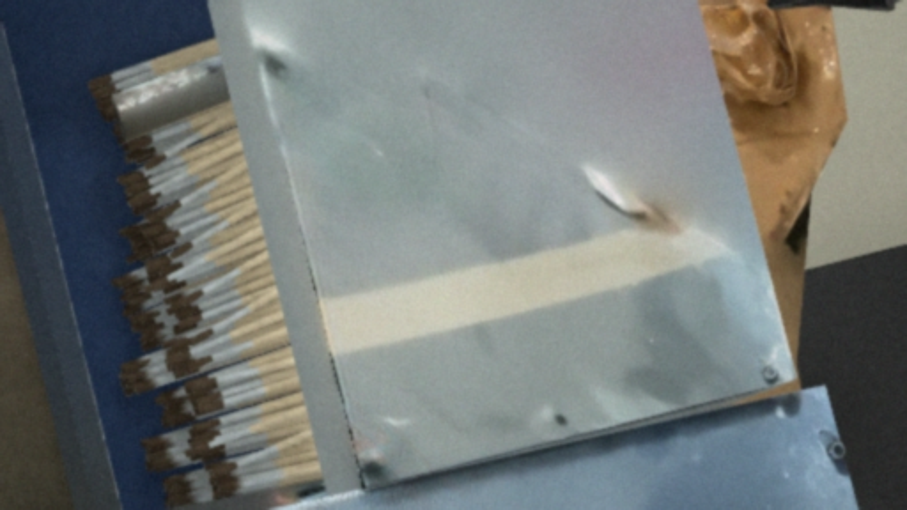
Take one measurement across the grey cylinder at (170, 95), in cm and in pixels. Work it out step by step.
Real span ~ 3.1 cm
Opposite edges: (163, 74), (180, 120)
Apparent span = sqrt((180 - 163)**2 + (120 - 74)**2) = 49 px
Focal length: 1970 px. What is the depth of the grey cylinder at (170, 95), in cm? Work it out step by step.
Depth = focal length * real span / apparent span = 1970 * 3.1 / 49 = 124.6 cm
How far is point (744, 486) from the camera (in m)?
0.89
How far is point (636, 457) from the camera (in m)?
0.88
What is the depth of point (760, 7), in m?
1.37
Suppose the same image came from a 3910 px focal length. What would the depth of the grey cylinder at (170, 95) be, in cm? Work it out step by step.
Depth = focal length * real span / apparent span = 3910 * 3.1 / 49 = 247.4 cm
